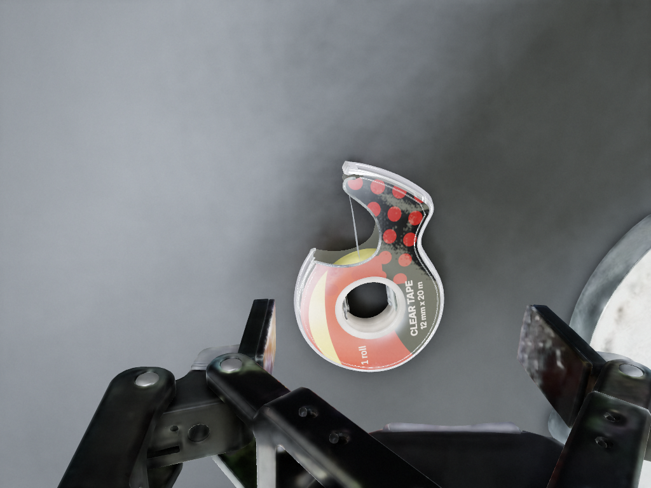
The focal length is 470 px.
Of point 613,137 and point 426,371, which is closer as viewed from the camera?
point 613,137

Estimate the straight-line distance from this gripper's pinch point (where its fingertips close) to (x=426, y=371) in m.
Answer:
0.077

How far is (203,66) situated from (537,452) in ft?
0.565

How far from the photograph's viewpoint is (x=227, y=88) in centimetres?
18.9

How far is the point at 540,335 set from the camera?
14.8cm

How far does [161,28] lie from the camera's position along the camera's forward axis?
0.597 feet

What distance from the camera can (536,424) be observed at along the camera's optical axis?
246 mm

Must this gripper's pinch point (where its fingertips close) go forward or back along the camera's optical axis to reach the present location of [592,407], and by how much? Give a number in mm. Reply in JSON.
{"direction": "back", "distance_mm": 78}

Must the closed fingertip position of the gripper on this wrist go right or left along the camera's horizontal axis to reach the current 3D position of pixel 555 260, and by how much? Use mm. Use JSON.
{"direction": "right", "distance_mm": 82}

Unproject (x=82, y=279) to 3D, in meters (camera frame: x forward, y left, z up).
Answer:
(0.214, 0.111, -0.016)

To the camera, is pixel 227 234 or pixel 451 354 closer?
pixel 227 234

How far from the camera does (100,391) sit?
0.233 metres

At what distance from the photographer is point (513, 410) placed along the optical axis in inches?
9.56

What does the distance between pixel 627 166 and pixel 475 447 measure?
0.168m

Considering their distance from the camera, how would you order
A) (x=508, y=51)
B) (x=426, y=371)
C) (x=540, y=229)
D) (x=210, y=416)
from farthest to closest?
(x=426, y=371), (x=540, y=229), (x=508, y=51), (x=210, y=416)

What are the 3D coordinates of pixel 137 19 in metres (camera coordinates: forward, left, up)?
(0.181, 0.073, 0.087)

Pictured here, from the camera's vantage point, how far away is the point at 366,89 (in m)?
0.191

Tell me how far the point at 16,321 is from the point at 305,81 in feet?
0.569

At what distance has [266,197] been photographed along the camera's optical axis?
0.204 metres

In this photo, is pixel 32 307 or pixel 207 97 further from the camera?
pixel 32 307

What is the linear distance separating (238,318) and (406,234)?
0.090 metres

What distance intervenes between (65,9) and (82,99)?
33mm

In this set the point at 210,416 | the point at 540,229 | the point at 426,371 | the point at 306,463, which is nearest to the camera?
the point at 306,463

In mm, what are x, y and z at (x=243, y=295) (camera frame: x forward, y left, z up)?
(218, 38, -24)

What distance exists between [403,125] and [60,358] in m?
0.195

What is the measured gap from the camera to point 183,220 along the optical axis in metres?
0.206

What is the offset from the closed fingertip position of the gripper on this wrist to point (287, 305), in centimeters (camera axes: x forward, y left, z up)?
(4.7, 4.3, -0.4)
